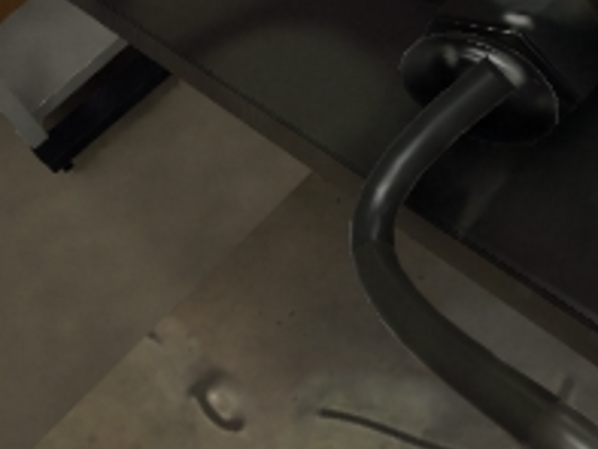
Operator: camera to pixel [10, 59] distance pls
Give it in m. No need to be exact.
Robot: about 1.36 meters
Operator: What's the range from the camera to pixel [217, 153]? Give it in m. No need to be exact.
Robot: about 1.26 meters
Operator: please estimate depth for pixel [341, 68]
Give it in m. No need to be exact.
Robot: about 0.15 meters
Operator: closer one? pixel [168, 16] / pixel [223, 350]
Robot: pixel [168, 16]
